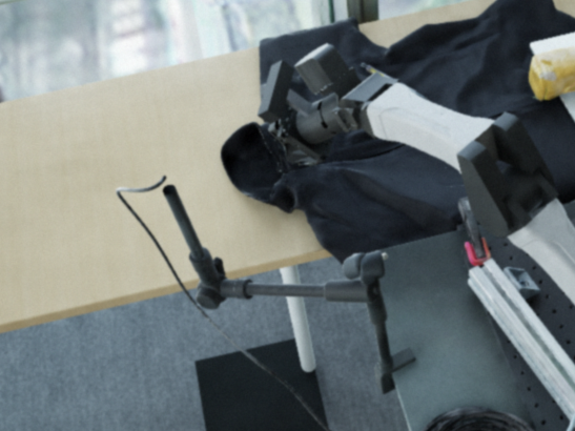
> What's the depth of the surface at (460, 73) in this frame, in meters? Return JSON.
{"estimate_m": 1.68}
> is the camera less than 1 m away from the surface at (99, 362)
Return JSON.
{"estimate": false}
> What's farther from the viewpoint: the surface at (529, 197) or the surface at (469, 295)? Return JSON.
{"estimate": "surface at (469, 295)"}
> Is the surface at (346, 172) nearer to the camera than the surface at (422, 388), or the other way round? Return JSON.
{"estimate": "surface at (422, 388)"}
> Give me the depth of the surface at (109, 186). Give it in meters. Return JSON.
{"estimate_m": 1.66}
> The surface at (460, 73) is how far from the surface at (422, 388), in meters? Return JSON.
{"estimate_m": 0.60}
